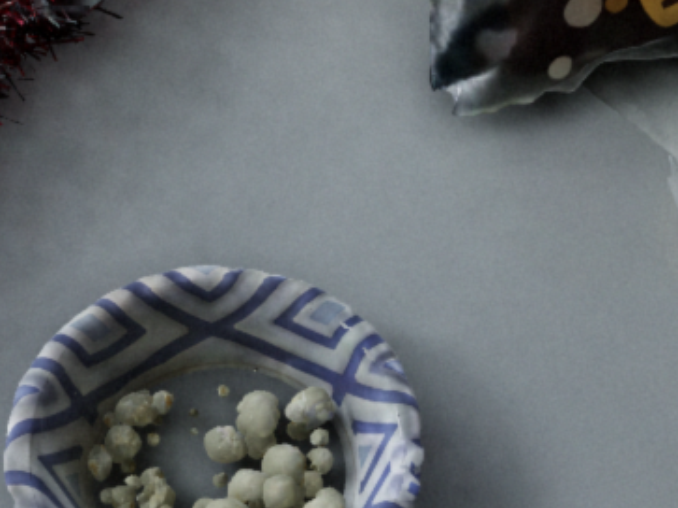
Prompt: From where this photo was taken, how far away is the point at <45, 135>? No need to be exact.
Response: ~85 cm

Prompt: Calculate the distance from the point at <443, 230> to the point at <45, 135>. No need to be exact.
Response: ~17 cm

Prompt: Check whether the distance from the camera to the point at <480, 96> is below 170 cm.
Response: yep

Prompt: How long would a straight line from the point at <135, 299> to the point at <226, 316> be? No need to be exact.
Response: ~4 cm

